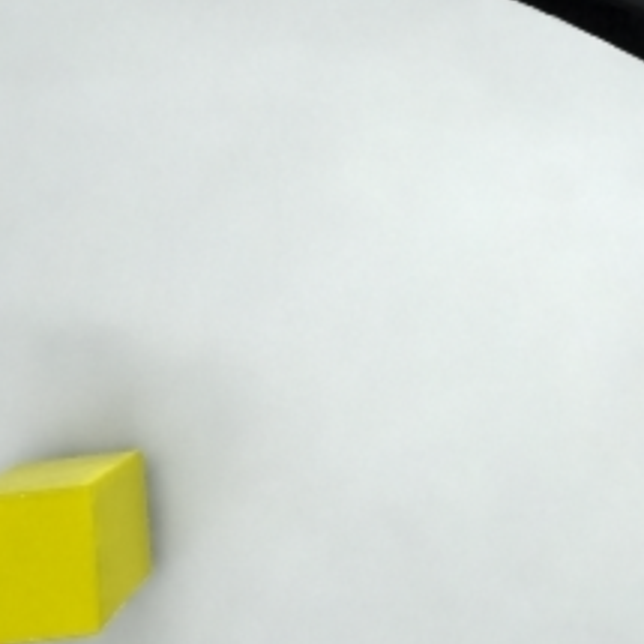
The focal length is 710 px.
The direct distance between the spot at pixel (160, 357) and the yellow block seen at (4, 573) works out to 8.8 centimetres.
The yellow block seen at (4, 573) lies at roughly 27.5 centimetres from the camera.
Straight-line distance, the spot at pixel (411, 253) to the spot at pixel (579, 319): 7.7 centimetres.
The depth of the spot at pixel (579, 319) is 29.2 centimetres.
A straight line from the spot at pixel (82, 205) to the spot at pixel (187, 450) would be 11.0 centimetres long.
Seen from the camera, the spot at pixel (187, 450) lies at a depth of 31.7 centimetres.
